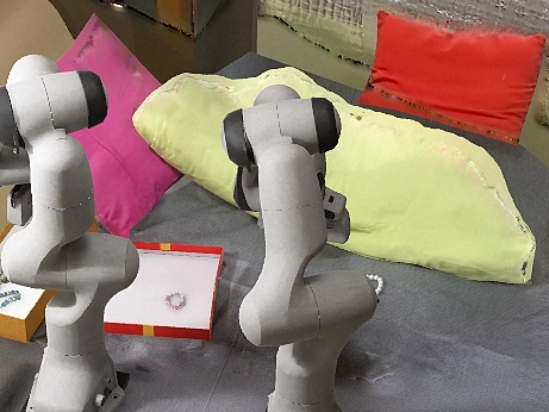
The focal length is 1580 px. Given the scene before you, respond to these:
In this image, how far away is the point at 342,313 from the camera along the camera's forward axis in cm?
281.5

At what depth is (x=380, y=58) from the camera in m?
3.937

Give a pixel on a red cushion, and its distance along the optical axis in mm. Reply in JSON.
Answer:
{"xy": [459, 77], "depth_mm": 3825}

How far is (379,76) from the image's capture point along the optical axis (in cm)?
393.2

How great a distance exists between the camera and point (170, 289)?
11.150 ft

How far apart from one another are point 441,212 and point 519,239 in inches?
7.82

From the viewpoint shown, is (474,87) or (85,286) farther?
(474,87)

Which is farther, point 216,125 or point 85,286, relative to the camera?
point 216,125

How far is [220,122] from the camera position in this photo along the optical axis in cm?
362.0

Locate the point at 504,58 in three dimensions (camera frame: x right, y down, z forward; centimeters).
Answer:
(55.2, -35.3, 379.5)

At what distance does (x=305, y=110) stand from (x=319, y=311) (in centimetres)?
36.2

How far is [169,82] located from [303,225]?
0.980 m

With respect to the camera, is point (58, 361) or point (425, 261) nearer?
point (58, 361)

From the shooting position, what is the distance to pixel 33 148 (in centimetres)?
272.8

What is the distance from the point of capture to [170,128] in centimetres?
357.3

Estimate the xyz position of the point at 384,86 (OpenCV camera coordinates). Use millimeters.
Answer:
(272, -297, 3922)

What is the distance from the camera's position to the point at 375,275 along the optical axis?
3439mm

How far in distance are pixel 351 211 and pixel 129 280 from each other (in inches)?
31.18
